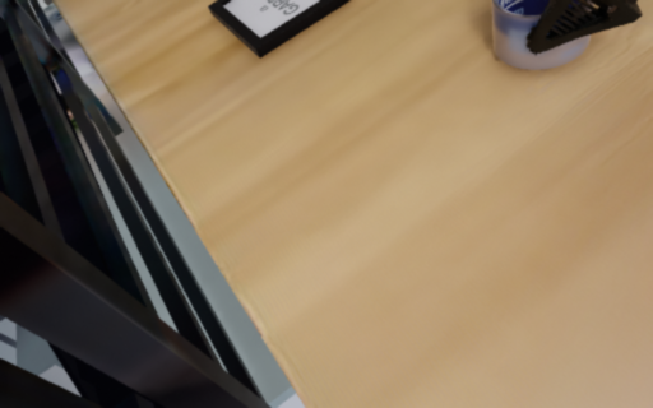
Estimate the extra distance from the camera to the spot at pixel (267, 32) compared with the spot at pixel (529, 50). (Unit: m) 0.175
is the spot at pixel (535, 31) nearer to camera compared to the spot at pixel (248, 27) Yes
is the spot at pixel (244, 3) closer than 1 metre to the camera Yes
Check whether the distance from the camera to the spot at pixel (281, 0) is below 1 metre. Yes
